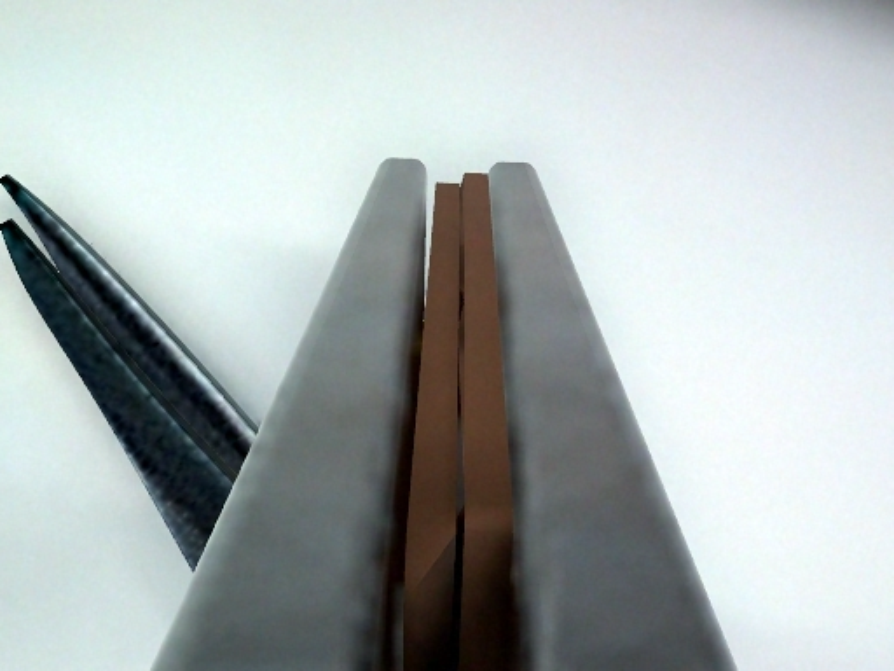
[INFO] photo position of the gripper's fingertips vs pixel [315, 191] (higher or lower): lower
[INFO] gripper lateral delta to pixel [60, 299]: left: 1.6 inches
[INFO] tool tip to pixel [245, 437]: 1.2 inches
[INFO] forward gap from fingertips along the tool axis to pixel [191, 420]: 0.4 inches
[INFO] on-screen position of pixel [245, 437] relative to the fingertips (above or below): below
